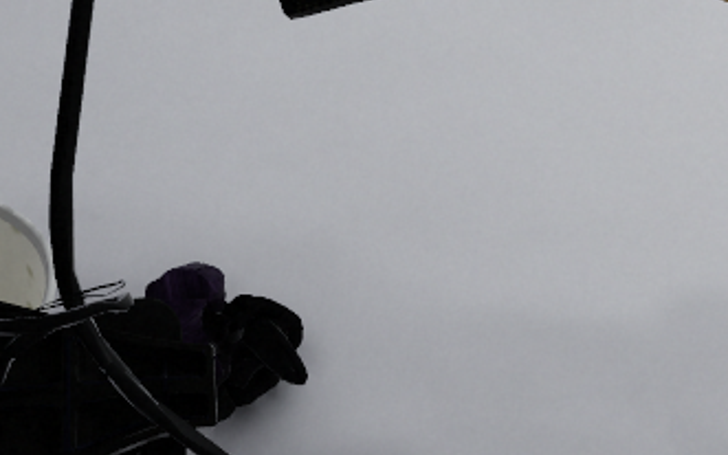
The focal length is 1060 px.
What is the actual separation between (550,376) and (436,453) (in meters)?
0.066

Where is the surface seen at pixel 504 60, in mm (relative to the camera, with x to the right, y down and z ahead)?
(86, -102, 639)

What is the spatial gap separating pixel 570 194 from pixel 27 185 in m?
0.271

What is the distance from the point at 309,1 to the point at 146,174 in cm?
19.4

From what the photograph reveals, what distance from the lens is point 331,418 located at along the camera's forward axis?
0.433m

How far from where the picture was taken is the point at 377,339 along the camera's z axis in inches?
18.32

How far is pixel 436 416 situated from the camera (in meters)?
0.437

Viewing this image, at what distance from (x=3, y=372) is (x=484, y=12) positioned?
0.518 meters

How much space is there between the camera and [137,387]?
0.757 feet

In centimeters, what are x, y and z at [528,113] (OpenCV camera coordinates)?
(9.5, -6.5, 60.0)

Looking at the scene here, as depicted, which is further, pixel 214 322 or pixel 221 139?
pixel 221 139

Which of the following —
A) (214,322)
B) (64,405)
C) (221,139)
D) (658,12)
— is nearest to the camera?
(64,405)

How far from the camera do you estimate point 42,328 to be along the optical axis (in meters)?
0.199

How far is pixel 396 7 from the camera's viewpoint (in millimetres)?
674

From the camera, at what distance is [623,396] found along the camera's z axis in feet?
1.482

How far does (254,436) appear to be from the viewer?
424 mm

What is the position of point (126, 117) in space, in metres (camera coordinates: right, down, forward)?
(-0.125, -0.059, 0.566)

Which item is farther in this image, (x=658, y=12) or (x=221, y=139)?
(x=658, y=12)

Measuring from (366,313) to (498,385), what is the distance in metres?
0.067

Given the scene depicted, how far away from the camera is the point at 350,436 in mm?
427

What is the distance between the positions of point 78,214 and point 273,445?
6.32 inches

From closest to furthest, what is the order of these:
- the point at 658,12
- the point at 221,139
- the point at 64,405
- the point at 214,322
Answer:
the point at 64,405 → the point at 214,322 → the point at 221,139 → the point at 658,12
